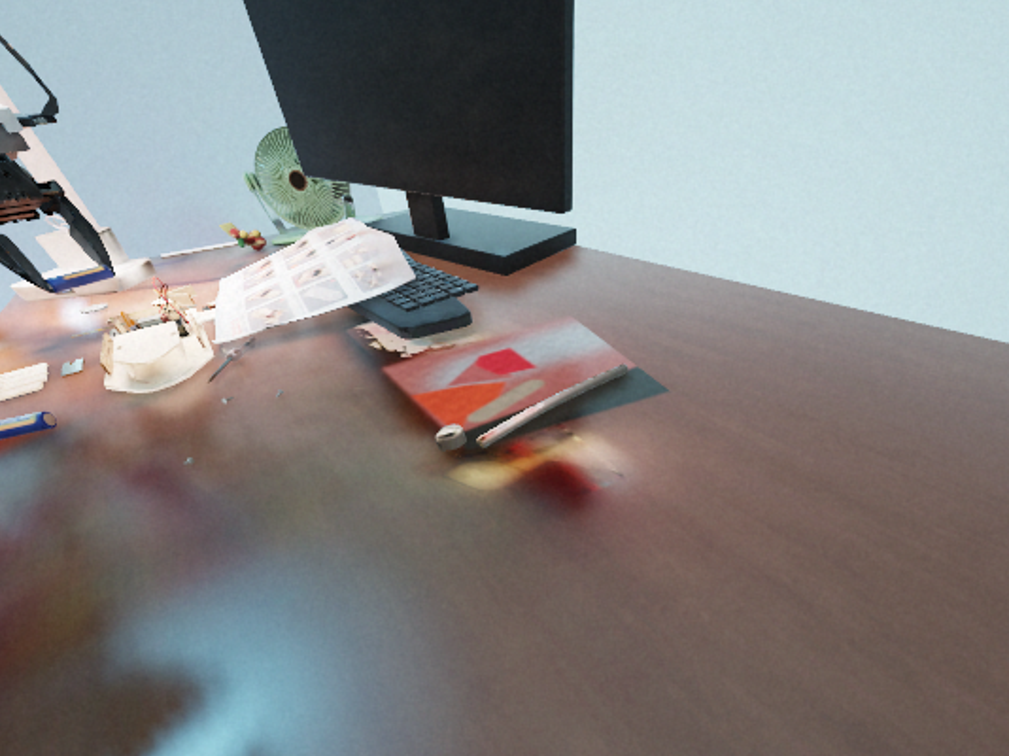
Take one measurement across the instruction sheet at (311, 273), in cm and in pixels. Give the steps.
Actual size ≈ 23.5 cm
Edge pixels: (215, 306), (398, 245)
Size in pixels = √((398 - 215)² + (306 - 245)²) = 193 px
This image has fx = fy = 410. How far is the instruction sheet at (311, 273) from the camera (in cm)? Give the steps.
Distance from the camera = focal length · actual size / size in pixels = 410 · 23.5 / 193 = 49.9 cm
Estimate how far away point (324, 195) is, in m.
0.764
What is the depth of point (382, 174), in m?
0.565
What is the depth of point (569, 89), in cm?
37.6
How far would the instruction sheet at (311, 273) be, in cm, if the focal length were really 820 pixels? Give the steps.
Distance from the camera = focal length · actual size / size in pixels = 820 · 23.5 / 193 = 99.8 cm
